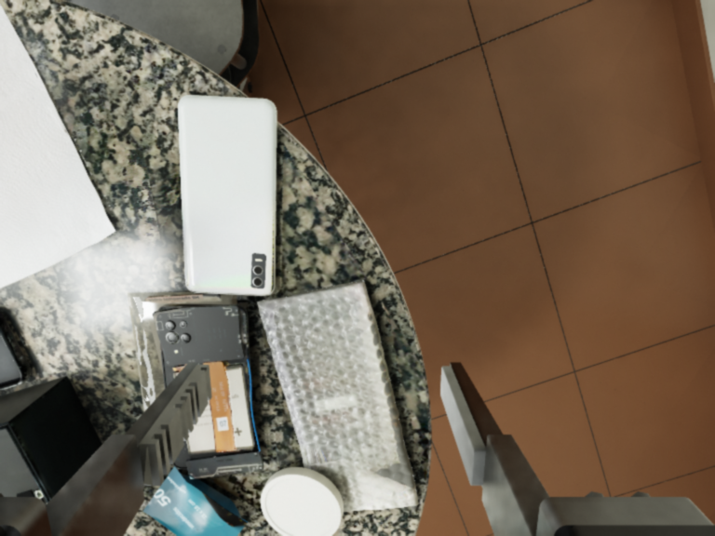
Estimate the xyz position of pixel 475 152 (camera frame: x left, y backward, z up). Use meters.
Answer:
(-0.278, -1.093, 0.274)

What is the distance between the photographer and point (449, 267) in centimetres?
116.4

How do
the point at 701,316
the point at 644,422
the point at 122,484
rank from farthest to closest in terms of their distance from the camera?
the point at 644,422 > the point at 701,316 > the point at 122,484

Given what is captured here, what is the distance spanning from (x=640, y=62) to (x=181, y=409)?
1.25 meters

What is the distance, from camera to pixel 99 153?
1.195 ft

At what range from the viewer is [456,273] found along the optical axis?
1168mm

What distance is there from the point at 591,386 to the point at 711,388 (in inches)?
12.85

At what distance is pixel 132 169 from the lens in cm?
36.8

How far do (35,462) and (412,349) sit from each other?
31.0 cm

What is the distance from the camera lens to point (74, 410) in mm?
409

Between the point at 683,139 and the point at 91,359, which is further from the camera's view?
the point at 683,139

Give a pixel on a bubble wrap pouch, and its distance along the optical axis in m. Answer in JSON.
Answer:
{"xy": [303, 339], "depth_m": 0.392}

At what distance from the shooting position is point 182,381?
14.2cm

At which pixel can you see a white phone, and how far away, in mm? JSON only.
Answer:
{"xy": [240, 242], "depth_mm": 374}

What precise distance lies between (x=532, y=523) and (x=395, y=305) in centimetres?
31.3

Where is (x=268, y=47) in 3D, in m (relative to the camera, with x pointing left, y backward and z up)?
(0.199, -1.035, 0.493)

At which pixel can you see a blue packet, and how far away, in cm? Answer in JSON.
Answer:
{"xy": [181, 513], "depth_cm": 41.9}

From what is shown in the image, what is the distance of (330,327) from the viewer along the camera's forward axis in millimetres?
390

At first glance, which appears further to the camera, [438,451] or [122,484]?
[438,451]

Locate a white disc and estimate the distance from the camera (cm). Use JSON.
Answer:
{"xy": [320, 502], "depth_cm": 41.9}

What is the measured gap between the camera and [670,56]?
1.04 m
